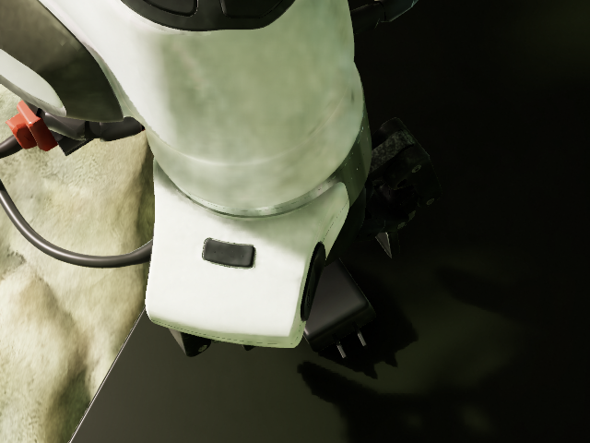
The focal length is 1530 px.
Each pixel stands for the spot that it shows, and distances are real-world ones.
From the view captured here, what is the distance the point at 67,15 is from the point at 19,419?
432 mm

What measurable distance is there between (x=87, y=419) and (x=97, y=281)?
139mm

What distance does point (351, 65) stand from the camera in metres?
0.558

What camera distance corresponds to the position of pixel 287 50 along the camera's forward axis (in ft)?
1.646

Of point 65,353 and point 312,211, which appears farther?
point 65,353

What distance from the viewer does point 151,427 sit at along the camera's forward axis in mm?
819

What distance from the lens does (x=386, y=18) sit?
2.212ft

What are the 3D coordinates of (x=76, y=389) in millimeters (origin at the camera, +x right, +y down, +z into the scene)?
(-134, 103, 935)

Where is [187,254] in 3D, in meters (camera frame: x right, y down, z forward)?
(-0.043, 0.013, 0.605)

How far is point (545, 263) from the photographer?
82.2cm

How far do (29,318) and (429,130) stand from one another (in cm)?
27.2

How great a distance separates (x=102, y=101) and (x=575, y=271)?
34.6 centimetres

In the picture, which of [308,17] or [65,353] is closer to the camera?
[308,17]

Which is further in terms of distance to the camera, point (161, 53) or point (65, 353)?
point (65, 353)

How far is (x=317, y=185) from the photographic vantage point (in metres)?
0.593

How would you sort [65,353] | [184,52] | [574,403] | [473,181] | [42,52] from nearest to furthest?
[184,52] → [42,52] → [574,403] → [473,181] → [65,353]

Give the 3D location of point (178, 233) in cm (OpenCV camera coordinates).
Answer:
(-4.6, 0.5, 60.7)

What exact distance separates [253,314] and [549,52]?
0.346 metres

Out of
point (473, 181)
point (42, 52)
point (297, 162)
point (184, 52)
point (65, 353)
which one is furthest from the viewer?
point (65, 353)

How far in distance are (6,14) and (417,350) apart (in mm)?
351

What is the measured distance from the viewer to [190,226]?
0.606 meters

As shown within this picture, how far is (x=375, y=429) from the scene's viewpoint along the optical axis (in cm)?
79.9

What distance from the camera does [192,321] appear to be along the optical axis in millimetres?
604
